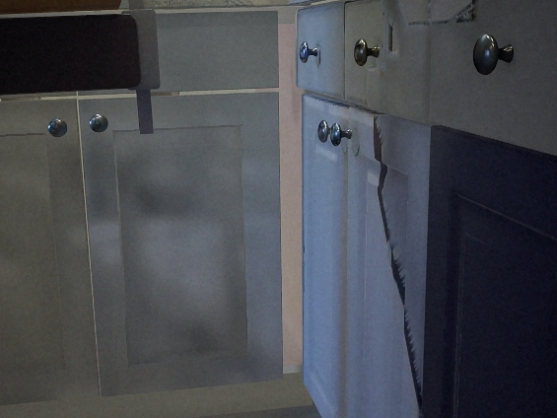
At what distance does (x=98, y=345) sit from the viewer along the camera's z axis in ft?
4.702

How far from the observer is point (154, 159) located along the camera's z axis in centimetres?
137.5

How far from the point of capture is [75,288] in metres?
1.399

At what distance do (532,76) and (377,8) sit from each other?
374 mm

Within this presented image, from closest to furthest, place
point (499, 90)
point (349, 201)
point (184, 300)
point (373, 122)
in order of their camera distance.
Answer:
point (499, 90), point (373, 122), point (349, 201), point (184, 300)

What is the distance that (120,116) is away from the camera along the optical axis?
134.5 centimetres

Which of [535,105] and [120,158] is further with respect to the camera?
[120,158]

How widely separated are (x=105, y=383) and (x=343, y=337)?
53.4 centimetres

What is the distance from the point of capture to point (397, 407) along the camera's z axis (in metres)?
0.971

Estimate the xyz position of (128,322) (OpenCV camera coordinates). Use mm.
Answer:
(-298, 227, 1442)

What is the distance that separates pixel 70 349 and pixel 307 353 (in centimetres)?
47.0

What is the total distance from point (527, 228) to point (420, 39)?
0.268 metres

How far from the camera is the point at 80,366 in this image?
143.6cm

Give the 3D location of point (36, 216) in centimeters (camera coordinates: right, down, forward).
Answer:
(-45.5, 1.4, 135.5)

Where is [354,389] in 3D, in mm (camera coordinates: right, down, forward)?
(118, 281, 1145)

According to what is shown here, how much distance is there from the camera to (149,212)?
139.5cm

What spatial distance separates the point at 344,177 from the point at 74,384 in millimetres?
712

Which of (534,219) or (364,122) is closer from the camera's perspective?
(534,219)

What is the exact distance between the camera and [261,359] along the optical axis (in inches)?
59.42

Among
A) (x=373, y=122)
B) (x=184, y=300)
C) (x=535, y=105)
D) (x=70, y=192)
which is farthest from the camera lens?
(x=184, y=300)

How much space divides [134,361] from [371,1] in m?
0.874

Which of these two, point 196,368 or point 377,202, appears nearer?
point 377,202

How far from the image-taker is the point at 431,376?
836mm
